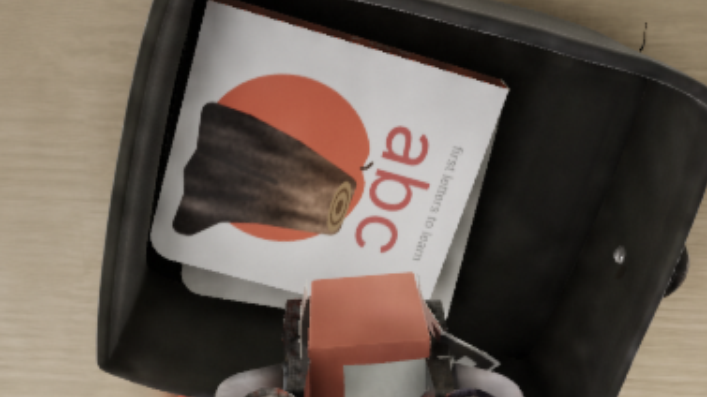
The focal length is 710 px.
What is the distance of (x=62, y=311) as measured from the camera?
291mm

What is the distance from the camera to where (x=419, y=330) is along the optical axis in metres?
0.151

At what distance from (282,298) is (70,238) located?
8.9 cm

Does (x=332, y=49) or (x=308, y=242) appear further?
(x=308, y=242)

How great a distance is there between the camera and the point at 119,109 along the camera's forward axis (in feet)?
0.855

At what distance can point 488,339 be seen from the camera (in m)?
0.295

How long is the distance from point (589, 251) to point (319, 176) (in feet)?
0.362

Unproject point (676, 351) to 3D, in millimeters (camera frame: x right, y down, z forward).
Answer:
(136, 64, 307)

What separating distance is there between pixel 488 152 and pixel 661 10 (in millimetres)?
83

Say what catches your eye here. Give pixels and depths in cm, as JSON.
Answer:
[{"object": "small white book", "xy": [270, 90], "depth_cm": 22.4}]

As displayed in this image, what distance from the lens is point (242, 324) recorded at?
269 mm

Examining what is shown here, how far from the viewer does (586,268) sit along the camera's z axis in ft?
0.893

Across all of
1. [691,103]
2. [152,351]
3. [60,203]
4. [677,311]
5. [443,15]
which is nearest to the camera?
[443,15]

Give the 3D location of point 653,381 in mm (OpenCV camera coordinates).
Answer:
(128, 78, 313)

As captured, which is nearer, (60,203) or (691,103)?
(691,103)

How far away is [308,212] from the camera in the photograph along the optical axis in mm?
240

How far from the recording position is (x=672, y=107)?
0.229 m

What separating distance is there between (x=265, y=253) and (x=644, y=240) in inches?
4.97
